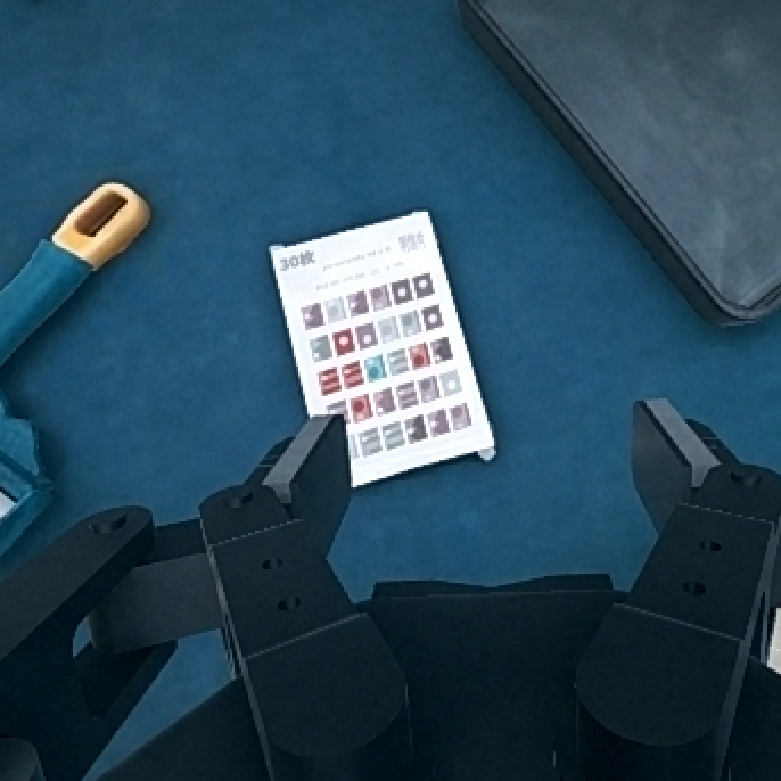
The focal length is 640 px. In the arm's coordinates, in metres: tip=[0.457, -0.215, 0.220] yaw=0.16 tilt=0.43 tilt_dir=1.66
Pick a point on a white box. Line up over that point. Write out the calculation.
White box: pixel (401, 379)
Where the gripper would land: (481, 450)
Gap right in the image ~ -0.044 m
Gap up in the image ~ 0.042 m
Image right, in the arm's axes = (cos(yaw), sin(yaw)) = (cos(0.16), sin(0.16)) = (0.987, 0.159)
Image up, in the arm's axes = (-sin(yaw), cos(yaw)) = (-0.159, 0.987)
Move = gap right * image right + gap up * image up = -0.044 * (0.987, 0.159) + 0.042 * (-0.159, 0.987) = (-0.050, 0.034) m
Target = tip + move = (0.457, -0.215) + (-0.050, 0.034) = (0.407, -0.181) m
Distance to move = sqrt((-0.050)**2 + 0.034**2) = 0.060 m
Lined up already (within 0.02 m)? 0.060 >= 0.02, so no
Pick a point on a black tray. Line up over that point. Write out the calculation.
Black tray: pixel (759, 133)
Where the gripper would land: (481, 450)
Gap right in the image ~ 0.184 m
Gap up in the image ~ 0.191 m
Image right, in the arm's axes = (cos(yaw), sin(yaw)) = (cos(0.16), sin(0.16)) = (0.987, 0.159)
Image up, in the arm's axes = (-sin(yaw), cos(yaw)) = (-0.159, 0.987)
Move = gap right * image right + gap up * image up = 0.184 * (0.987, 0.159) + 0.191 * (-0.159, 0.987) = (0.151, 0.218) m
Target = tip + move = (0.457, -0.215) + (0.151, 0.218) = (0.608, 0.003) m
Distance to move = sqrt(0.151**2 + 0.218**2) = 0.265 m
Lined up already (within 0.02 m)? 0.265 >= 0.02, so no
